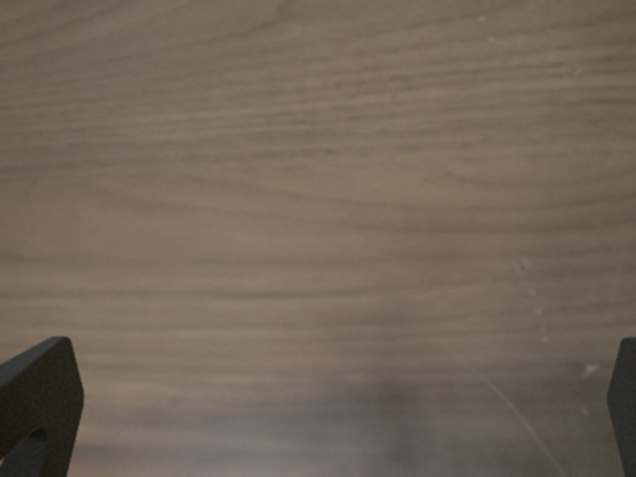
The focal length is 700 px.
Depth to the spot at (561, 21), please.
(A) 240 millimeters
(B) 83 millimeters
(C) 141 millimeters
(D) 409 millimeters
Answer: (A)
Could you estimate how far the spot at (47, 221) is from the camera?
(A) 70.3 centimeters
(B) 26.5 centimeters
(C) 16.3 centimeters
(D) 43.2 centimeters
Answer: (B)
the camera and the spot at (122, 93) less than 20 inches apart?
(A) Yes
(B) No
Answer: (A)
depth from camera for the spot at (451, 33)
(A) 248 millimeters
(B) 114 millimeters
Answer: (A)
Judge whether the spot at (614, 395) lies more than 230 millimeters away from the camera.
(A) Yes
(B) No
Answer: (B)
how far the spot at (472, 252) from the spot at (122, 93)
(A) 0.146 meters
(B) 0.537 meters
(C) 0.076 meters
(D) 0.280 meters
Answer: (A)
